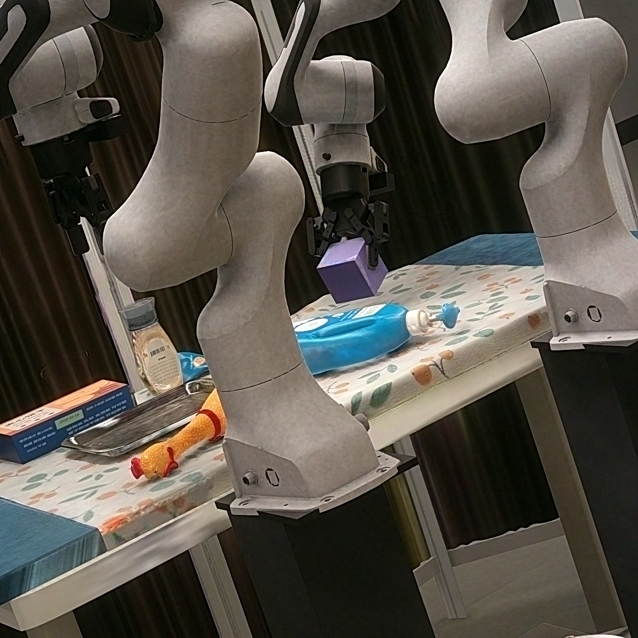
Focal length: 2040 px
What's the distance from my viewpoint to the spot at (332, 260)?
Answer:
3.13 m.
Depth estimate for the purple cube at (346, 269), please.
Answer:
3.11 m.
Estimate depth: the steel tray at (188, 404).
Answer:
3.00 m.
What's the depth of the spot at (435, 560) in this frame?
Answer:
3.81 m.
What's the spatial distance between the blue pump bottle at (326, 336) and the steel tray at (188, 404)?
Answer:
0.24 m.
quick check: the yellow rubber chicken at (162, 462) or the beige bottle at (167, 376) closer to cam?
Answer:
The yellow rubber chicken.
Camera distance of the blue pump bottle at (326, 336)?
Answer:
2.92 m.
